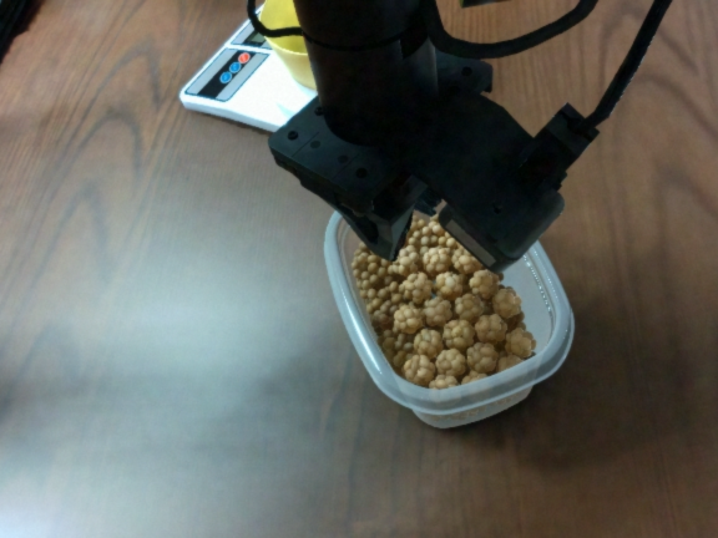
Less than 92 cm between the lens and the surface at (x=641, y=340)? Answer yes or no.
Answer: yes
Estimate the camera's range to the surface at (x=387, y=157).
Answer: 32.8 cm
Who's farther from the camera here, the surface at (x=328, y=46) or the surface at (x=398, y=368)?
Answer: the surface at (x=398, y=368)
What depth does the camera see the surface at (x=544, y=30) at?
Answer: 27.1 cm
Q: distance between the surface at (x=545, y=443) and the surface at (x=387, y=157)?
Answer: 20.9 cm
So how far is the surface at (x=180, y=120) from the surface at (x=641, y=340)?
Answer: 43.3 cm
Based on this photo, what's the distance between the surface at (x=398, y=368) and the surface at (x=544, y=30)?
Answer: 23.0 cm
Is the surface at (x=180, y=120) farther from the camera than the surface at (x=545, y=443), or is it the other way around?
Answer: the surface at (x=180, y=120)
